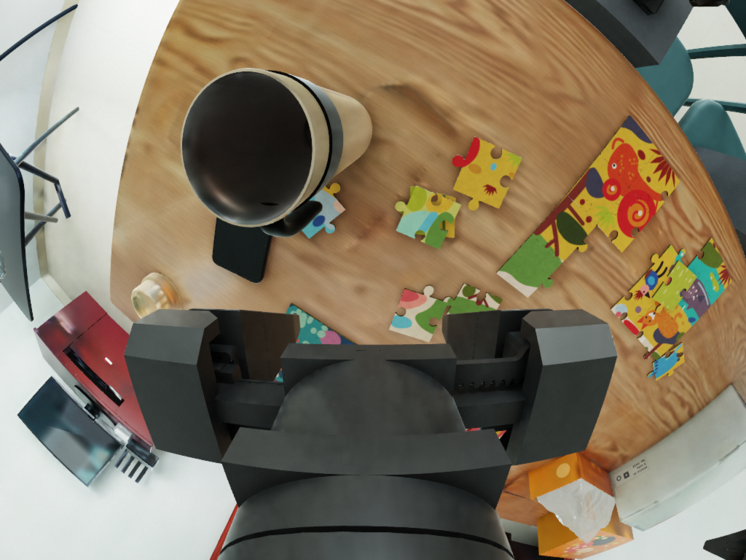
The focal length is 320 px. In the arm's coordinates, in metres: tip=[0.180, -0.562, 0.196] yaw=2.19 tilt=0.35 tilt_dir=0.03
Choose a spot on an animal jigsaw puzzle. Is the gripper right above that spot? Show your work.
Animal jigsaw puzzle: at (605, 184)
Where the gripper would land: (403, 229)
Gap right in the image ≈ 0.212 m
Gap up in the image ≈ 0.076 m
Image right, in the arm's axes = (cos(yaw), sin(yaw)) = (cos(2.19), sin(2.19)) = (-0.580, 0.814)
Image up, in the arm's axes = (-sin(yaw), cos(yaw)) = (-0.814, -0.580)
Move = gap right · image right + gap up · image up = 0.212 · (-0.580, 0.814) + 0.076 · (-0.814, -0.580) = (-0.185, 0.128) m
New position = tip + move = (0.180, -0.562) + (-0.185, 0.128) = (-0.005, -0.434) m
Distance to move = √((-0.185)² + 0.128²) = 0.225 m
Lined up (within 0.02 m)? 0.225 ≥ 0.02, so no
